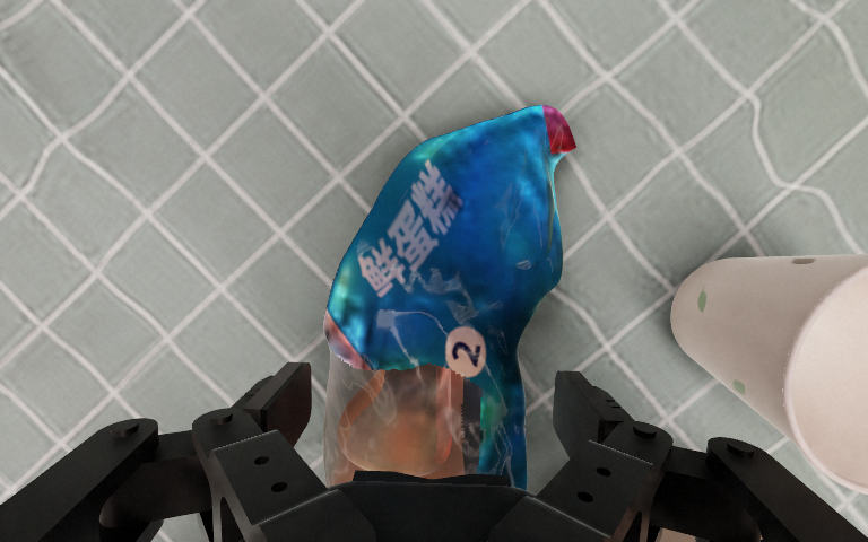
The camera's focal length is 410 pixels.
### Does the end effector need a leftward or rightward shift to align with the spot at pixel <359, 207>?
Left, judging by the image.

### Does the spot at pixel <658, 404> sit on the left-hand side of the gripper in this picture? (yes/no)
No.

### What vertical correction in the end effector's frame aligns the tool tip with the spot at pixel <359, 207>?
Go 6.5 centimeters up.

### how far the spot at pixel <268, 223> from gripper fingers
I estimate 10.6 centimeters.

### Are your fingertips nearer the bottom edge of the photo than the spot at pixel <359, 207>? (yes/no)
Yes.

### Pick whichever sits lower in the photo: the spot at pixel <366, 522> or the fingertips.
In the photo, the spot at pixel <366, 522> appears lower than the fingertips.

